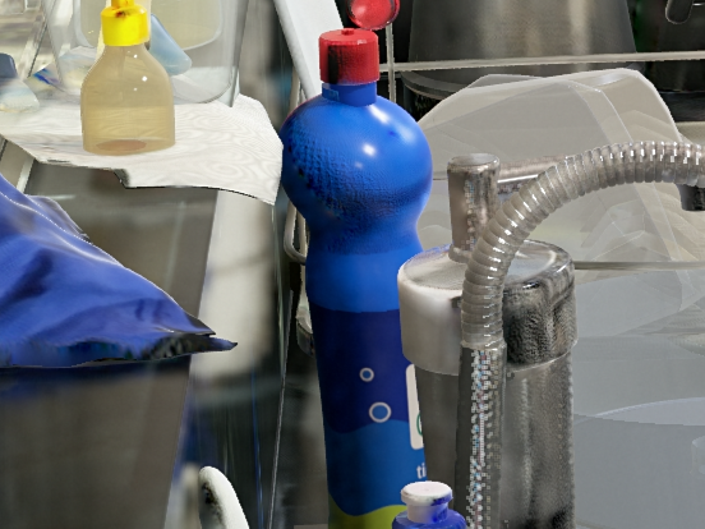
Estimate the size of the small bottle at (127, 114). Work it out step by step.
True span ≈ 4.6 cm
Endpoints: (127, 46), (127, 155)
Span in pixels = 155 − 46 = 109 px
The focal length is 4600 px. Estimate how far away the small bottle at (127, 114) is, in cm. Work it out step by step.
Distance = focal length × true span / span in pixels = 4600 × 4.6 / 109 = 194.1 cm
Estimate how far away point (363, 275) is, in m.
2.119
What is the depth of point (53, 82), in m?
2.038
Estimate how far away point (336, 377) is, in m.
2.134
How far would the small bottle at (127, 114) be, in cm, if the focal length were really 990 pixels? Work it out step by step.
Distance = focal length × true span / span in pixels = 990 × 4.6 / 109 = 41.8 cm
